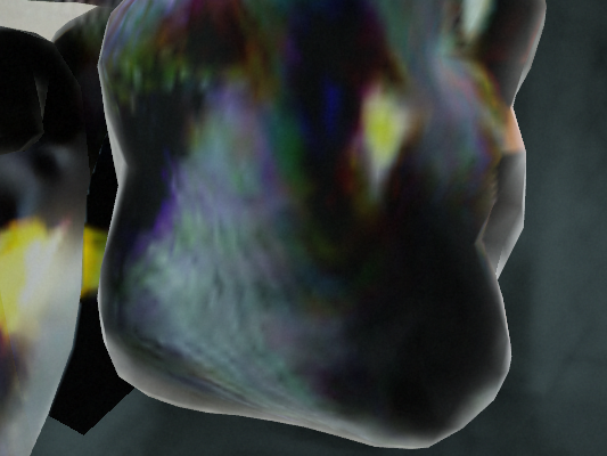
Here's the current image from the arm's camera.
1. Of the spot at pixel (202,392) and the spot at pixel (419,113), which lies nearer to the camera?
I'd say the spot at pixel (419,113).
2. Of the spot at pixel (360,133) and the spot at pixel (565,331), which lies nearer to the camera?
I'd say the spot at pixel (360,133).
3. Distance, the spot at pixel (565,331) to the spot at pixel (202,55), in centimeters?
I get 10.2 centimetres.
